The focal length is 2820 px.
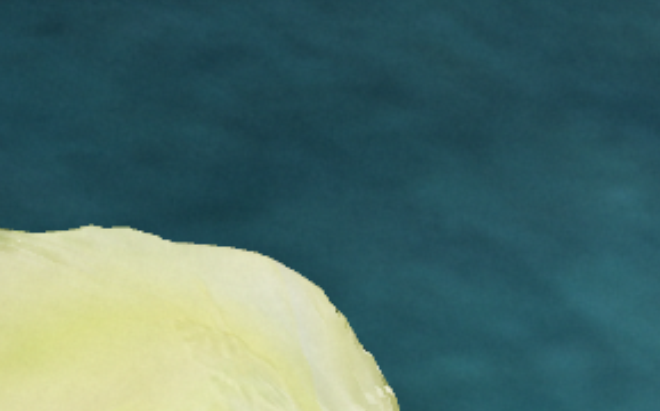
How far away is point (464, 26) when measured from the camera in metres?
0.454

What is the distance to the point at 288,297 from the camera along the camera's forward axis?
1.052ft

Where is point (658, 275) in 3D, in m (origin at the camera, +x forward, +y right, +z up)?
(0.401, 0.046, -0.010)

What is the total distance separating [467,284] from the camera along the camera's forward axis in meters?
0.392

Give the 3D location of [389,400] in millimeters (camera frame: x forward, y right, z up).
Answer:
(326, 7, -23)

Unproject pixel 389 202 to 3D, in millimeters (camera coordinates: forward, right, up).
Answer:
(407, 9, 0)

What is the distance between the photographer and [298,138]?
418 mm

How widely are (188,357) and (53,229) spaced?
9.4 centimetres

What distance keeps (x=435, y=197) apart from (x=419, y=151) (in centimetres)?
1.2

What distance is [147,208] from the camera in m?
0.396

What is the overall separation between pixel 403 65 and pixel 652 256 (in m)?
0.058

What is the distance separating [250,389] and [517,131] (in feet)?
0.465

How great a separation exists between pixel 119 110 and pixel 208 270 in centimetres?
10.4

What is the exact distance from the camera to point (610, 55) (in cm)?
45.3

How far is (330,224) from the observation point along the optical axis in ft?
1.311

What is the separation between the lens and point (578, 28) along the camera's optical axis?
45.9cm

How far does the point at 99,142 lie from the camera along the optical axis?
40.9 centimetres
